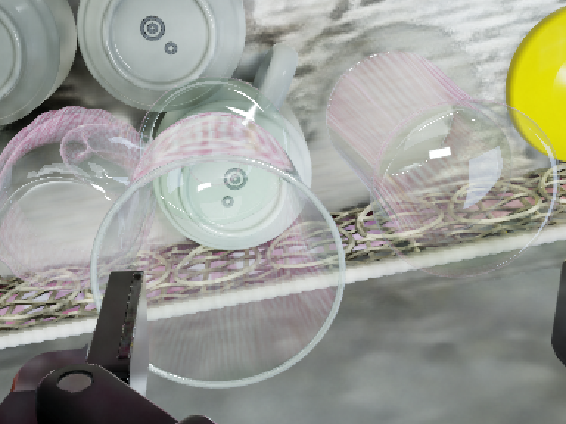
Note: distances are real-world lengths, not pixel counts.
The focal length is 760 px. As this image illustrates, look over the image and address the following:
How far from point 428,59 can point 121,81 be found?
165mm

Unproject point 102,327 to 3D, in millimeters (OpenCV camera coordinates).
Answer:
(-31, 20, 128)

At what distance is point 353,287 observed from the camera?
42.0 centimetres

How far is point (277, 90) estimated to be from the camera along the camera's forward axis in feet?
1.185

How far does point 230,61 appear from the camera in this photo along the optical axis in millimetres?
347

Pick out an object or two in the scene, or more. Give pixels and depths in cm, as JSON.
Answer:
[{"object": "tall clear glass", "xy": [411, 161], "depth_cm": 28.8}, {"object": "white cup", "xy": [148, 41], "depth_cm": 33.0}]

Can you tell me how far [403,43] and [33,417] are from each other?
32.9cm

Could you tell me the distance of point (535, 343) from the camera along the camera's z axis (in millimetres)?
340

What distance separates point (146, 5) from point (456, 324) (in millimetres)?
204

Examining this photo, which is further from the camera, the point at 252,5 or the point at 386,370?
the point at 252,5

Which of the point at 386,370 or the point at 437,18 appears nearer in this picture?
the point at 386,370

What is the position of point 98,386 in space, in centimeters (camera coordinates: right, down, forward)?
(-2.7, 2.5, 10.8)

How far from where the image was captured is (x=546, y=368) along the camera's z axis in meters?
0.323

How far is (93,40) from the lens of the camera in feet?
1.090

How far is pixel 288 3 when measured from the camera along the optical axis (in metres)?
0.385

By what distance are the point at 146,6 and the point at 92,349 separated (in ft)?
0.768

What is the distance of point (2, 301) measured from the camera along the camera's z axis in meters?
0.391
